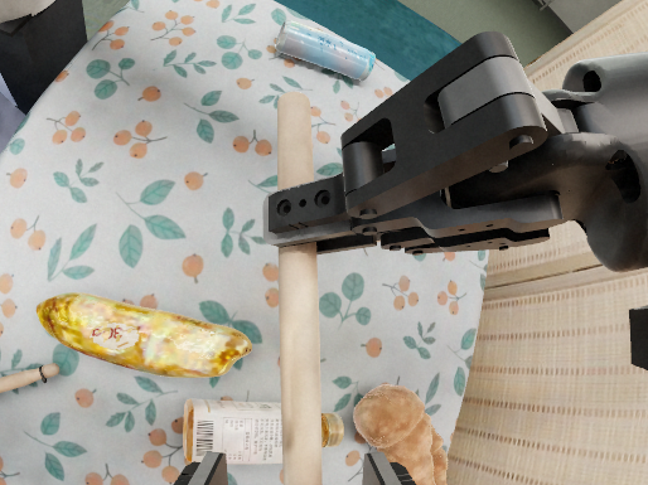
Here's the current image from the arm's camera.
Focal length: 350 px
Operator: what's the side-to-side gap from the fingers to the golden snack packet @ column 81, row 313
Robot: Left by 20.0 cm
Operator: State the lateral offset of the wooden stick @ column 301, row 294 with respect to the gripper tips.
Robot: Right by 0.3 cm
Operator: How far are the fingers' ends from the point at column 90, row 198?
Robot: 35.2 cm
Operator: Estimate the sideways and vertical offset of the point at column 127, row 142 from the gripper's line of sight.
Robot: Left by 19.9 cm, then up by 23.7 cm
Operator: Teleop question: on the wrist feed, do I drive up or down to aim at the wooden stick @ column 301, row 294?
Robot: Up
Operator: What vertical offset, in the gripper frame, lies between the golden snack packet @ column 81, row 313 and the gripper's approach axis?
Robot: Up by 4.4 cm
